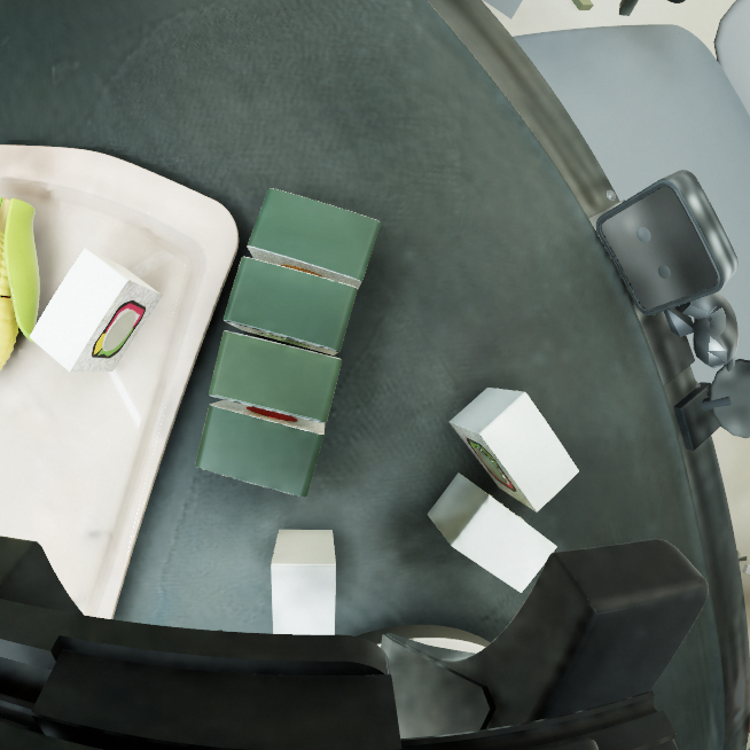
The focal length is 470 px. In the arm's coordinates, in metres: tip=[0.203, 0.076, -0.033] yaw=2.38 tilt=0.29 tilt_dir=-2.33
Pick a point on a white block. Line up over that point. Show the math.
White block: at (293, 571)
Where the gripper would land: (304, 634)
Error right in the image ≈ -0.003 m
Error up in the image ≈ 0.025 m
Image right, in the arm's axes = (cos(yaw), sin(yaw)) = (cos(2.38), sin(2.38)) = (-0.724, 0.690)
Image up, in the arm's axes = (-sin(yaw), cos(yaw)) = (-0.690, -0.724)
Move = error right × image right + error up × image up = -0.003 × (-0.724, 0.690) + 0.025 × (-0.690, -0.724) = (-0.015, -0.020) m
Goal = tip + move = (0.203, 0.076) + (-0.015, -0.020) = (0.188, 0.056) m
Length of the move = √((-0.015)² + (-0.020)²) = 0.025 m
Lined up before the move (within 0.02 m)? 0.025 ≥ 0.02, so no
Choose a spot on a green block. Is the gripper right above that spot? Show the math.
Green block: at (305, 298)
Where the gripper would land: (304, 634)
Error right in the image ≈ 0.000 m
Error up in the image ≈ 0.112 m
Image right, in the arm's axes = (cos(yaw), sin(yaw)) = (cos(2.38), sin(2.38)) = (-0.724, 0.690)
Image up, in the arm's axes = (-sin(yaw), cos(yaw)) = (-0.690, -0.724)
Move = error right × image right + error up × image up = 0.000 × (-0.724, 0.690) + 0.112 × (-0.690, -0.724) = (-0.077, -0.081) m
Goal = tip + move = (0.203, 0.076) + (-0.077, -0.081) = (0.126, -0.005) m
Length of the move = √((-0.077)² + (-0.081)²) = 0.112 m
Lined up (within 0.02 m)? 0.112 ≥ 0.02, so no
